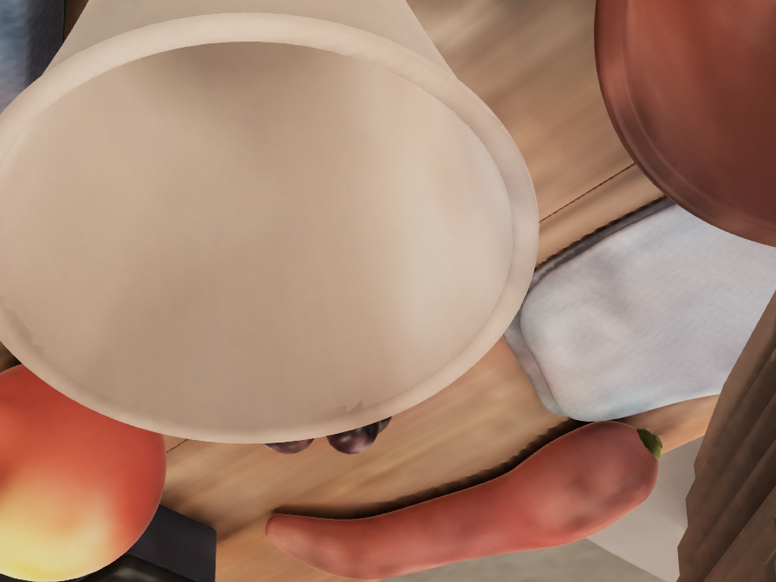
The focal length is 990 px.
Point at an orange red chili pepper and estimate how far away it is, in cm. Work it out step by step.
Pixel: (544, 487)
Edges: (302, 562), (658, 460)
Apparent size = sqrt((658 - 302)^2 + (562 - 460)^2) = 370 px
Real size: about 14.9 cm
Distance from the camera = focal length * real size / apparent size = 990 * 14.9 / 370 = 39.9 cm
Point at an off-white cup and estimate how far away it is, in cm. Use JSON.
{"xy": [361, 242], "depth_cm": 19.6}
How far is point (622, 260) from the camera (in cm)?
30.3
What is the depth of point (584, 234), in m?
0.307
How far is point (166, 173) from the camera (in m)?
0.208
